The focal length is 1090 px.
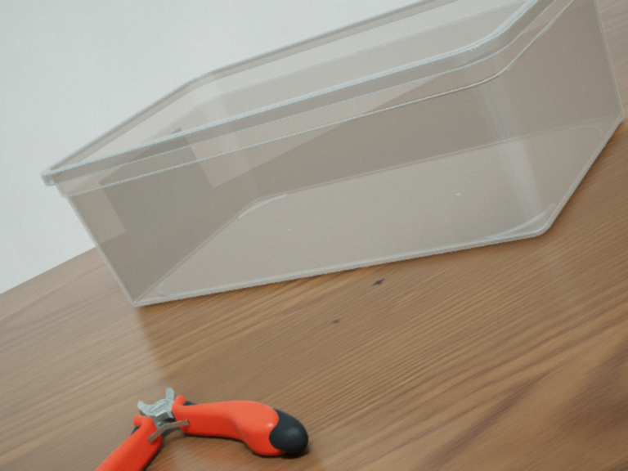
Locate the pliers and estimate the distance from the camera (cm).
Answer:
(260,427), 42.2 cm

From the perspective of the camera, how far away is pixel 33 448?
538 millimetres

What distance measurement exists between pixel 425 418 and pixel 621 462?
0.090 meters

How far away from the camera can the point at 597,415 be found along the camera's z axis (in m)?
0.362

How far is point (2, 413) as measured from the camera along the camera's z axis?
1.980 feet

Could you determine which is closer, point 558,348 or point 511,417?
point 511,417

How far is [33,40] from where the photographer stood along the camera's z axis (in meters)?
0.843

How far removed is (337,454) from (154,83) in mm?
529

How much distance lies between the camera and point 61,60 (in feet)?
2.795

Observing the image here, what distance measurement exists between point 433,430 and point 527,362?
47 millimetres

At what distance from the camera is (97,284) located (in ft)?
2.536

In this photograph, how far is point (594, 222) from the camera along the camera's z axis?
0.513 m

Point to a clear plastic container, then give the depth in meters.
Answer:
(500, 122), 0.500 meters

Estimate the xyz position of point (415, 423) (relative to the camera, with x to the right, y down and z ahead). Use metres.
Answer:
(0.038, 0.070, 0.407)

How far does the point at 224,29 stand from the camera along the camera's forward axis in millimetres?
888

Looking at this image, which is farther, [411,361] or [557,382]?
[411,361]

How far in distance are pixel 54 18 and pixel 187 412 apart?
18.66 inches

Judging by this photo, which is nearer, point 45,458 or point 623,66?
point 45,458

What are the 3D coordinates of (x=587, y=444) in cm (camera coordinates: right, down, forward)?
(8.7, 6.7, 34.9)
